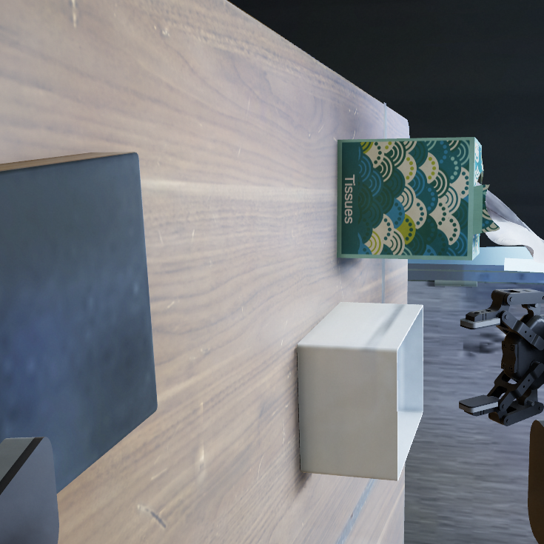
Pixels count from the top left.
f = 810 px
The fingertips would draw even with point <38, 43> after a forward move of 17.3 centimetres.
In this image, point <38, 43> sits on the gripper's left.
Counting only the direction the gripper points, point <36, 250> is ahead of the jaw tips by 12.4 centimetres.
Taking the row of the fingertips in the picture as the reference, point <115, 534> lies below it.
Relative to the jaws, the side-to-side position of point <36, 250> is 8.3 centimetres to the left.
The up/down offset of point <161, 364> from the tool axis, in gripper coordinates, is 5.7 centimetres down.
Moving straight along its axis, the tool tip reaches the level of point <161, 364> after 25.3 centimetres.
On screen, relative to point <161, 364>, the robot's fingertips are lower.
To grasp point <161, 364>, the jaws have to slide left.
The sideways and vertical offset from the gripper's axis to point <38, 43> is 9.1 centimetres to the left and 9.1 centimetres up.
